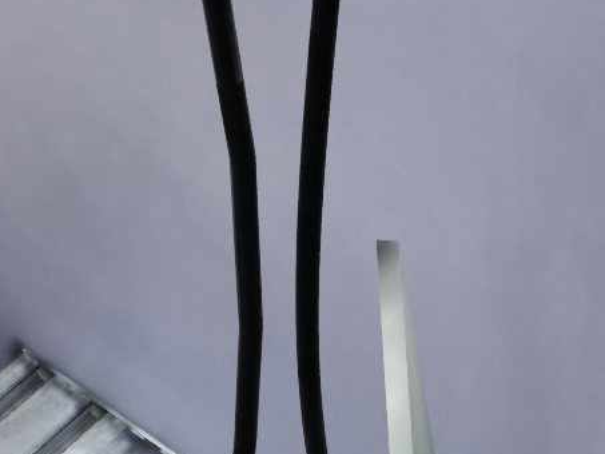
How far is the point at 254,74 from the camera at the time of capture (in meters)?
0.883

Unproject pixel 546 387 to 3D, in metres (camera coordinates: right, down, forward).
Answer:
(0.083, 0.055, 0.881)

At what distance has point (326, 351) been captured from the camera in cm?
95.6

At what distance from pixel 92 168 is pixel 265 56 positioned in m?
0.136

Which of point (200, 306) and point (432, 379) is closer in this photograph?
point (432, 379)

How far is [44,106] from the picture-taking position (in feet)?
3.221

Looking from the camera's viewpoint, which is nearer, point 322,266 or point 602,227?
point 602,227

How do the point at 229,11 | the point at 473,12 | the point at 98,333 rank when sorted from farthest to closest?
the point at 98,333
the point at 473,12
the point at 229,11

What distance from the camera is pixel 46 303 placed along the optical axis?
1.071 metres

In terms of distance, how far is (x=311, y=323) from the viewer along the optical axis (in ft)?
1.671

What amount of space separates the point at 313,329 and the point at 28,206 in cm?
53.5

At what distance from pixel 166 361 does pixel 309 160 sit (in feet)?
1.878

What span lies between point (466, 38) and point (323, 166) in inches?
13.17

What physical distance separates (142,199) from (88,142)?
0.030 metres

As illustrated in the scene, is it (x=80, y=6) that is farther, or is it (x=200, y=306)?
(x=200, y=306)

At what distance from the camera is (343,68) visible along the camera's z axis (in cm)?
84.9

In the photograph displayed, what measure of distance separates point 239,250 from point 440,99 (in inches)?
13.94

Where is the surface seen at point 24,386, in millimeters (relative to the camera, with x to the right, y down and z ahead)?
(-119, 68, 1101)

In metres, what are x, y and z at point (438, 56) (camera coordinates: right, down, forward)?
(0.043, -0.054, 0.814)

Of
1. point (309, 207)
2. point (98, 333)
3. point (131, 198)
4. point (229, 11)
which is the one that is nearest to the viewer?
point (229, 11)

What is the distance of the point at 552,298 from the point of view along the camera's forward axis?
2.788 feet

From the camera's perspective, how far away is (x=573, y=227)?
82.1 centimetres

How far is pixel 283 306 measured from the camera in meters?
0.957
